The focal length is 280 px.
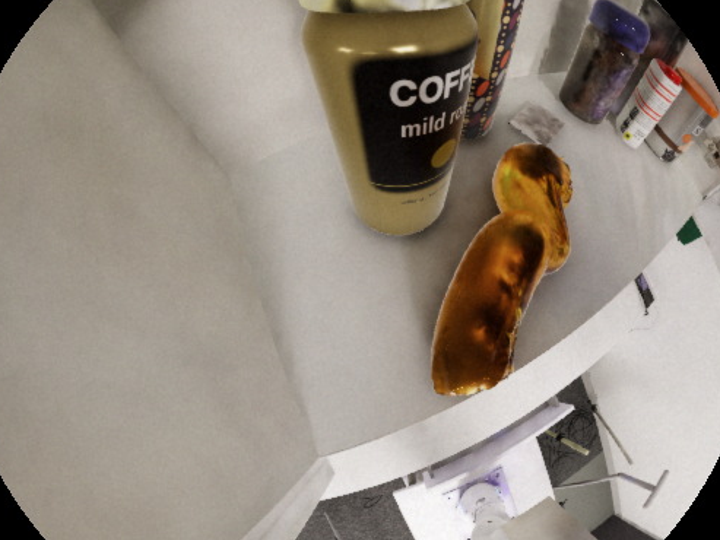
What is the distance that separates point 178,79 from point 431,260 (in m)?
0.226

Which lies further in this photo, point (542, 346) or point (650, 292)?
point (650, 292)

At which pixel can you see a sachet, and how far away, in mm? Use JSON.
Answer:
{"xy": [533, 118], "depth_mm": 221}

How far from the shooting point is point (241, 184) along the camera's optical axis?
0.240m

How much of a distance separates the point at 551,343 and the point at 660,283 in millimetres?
1225

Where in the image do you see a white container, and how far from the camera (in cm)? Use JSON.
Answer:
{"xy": [630, 121], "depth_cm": 18.3}

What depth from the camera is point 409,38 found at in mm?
66

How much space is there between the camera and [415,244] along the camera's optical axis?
199 millimetres

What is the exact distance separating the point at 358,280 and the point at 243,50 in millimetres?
188

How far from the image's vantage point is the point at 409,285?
19.1cm

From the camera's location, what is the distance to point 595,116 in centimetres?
20.2

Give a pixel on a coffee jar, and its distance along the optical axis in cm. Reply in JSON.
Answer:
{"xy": [377, 62], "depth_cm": 7.3}

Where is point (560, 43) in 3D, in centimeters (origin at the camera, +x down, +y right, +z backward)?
(-28.1, 24.9, -20.2)

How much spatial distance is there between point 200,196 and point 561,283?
0.267m

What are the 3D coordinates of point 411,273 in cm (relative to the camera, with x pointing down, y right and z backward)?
(0.2, 3.6, -19.3)

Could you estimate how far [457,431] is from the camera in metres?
0.720

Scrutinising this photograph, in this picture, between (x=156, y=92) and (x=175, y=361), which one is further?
(x=156, y=92)

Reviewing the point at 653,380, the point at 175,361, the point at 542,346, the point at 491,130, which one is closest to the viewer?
the point at 175,361

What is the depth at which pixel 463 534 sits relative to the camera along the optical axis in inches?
27.57

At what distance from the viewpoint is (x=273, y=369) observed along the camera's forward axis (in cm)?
16.7
